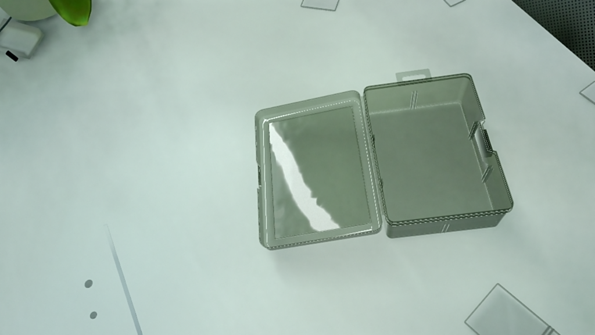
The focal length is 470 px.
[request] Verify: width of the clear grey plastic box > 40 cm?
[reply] no
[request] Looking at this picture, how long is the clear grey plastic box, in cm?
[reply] The estimated length of the clear grey plastic box is 23.5 cm.
